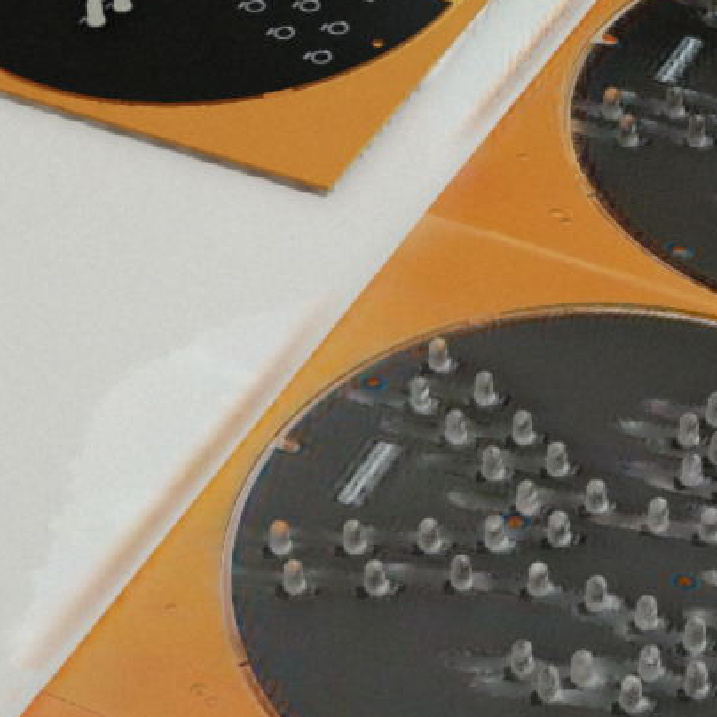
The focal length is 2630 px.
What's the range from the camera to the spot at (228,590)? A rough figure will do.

66cm

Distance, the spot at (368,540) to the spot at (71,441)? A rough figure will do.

9cm

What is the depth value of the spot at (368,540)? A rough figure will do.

66cm

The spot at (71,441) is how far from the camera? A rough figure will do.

70cm

